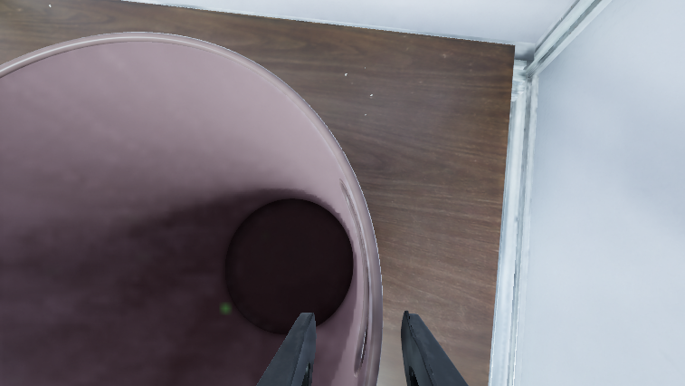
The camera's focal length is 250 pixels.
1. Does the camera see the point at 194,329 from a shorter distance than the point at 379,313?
no
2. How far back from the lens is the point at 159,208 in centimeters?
24
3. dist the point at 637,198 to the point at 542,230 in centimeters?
14
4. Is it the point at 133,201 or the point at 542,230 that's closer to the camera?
point at 133,201
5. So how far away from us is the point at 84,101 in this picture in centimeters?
14
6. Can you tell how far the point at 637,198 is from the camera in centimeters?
24
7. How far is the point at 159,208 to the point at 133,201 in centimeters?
3
